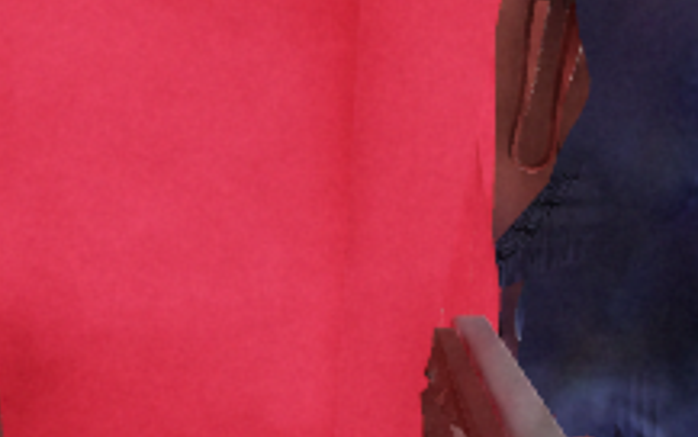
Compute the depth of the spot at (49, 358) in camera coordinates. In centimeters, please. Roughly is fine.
10 centimeters

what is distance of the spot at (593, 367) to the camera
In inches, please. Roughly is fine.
14 inches

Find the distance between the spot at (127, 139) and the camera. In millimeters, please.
97 millimeters

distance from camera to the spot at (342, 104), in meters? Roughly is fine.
0.10 meters

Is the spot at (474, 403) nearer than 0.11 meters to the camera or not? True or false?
true

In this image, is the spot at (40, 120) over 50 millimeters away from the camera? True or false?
true

